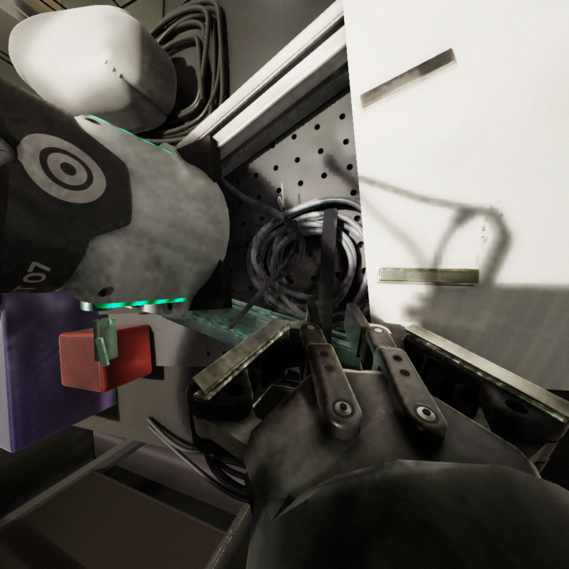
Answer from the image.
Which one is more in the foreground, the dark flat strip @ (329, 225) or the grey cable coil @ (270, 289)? The nearer one is the dark flat strip.
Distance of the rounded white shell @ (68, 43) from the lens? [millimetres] 236 mm or so.
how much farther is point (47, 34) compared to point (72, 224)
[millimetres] 120 mm behind.
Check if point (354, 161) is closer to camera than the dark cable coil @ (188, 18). yes
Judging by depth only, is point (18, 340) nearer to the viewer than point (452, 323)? no
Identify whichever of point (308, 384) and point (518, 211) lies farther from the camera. That's point (518, 211).
